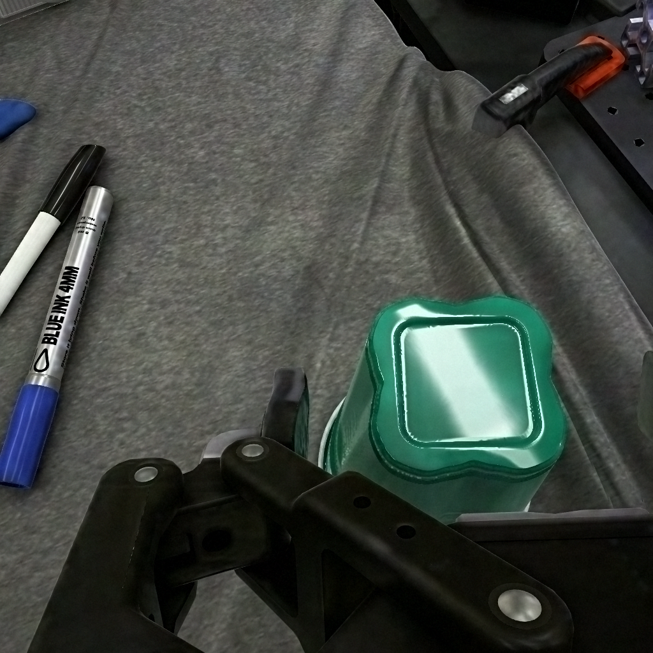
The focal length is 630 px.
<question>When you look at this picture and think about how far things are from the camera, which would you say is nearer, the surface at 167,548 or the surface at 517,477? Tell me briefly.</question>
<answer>Should be the surface at 167,548.</answer>
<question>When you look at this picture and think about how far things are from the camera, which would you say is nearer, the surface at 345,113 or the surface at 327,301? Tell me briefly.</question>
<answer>Should be the surface at 327,301.</answer>
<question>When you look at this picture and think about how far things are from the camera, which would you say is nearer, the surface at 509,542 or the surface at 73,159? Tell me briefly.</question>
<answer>Should be the surface at 509,542.</answer>
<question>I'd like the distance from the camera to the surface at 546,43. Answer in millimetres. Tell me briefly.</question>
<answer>About 402 millimetres from the camera.</answer>
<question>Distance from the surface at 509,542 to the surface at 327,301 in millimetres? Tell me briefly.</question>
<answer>243 millimetres or so.</answer>
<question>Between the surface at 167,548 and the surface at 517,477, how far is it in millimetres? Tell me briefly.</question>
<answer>Just about 105 millimetres.</answer>
